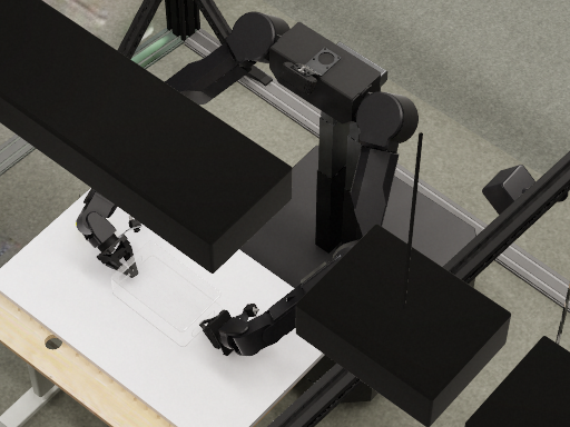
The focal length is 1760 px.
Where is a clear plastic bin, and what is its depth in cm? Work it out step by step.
Pixel: (145, 286)
Opposite edges: (125, 262), (202, 321)
Size in the image = √((202 − 125)² + (321 − 262)²) = 97 px
Physical size ≈ 25.4 cm
Distance = focal length × physical size ÷ size in the image = 1760 × 25.4 ÷ 97 = 460.9 cm
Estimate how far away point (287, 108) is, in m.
5.626
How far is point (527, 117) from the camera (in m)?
5.613
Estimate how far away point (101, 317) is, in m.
4.463
